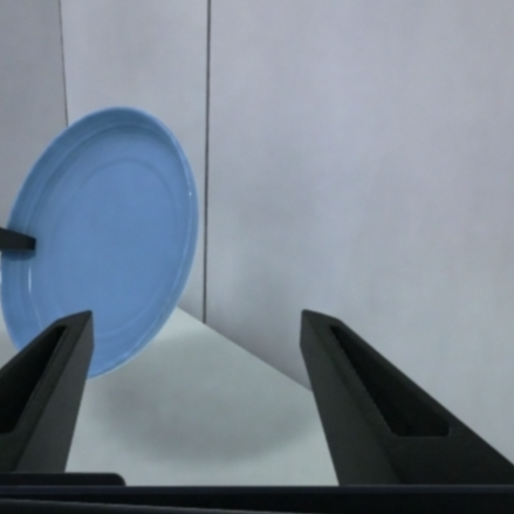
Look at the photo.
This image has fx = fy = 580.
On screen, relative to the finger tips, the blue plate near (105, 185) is higher.
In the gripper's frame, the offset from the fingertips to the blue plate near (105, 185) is 63 millimetres left, 39 millimetres down and 314 millimetres forward.
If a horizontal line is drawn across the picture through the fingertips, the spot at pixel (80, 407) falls below it.
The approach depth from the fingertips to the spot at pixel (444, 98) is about 280 millimetres.
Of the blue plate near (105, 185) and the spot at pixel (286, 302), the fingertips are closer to the blue plate near (105, 185).
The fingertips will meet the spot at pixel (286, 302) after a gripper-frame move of 94 millimetres right, 171 millimetres down and 389 millimetres forward.
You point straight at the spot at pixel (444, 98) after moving 171 millimetres right and 29 millimetres up.
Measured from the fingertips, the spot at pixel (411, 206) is 338 millimetres away.
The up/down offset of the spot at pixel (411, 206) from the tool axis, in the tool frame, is 50 millimetres down.
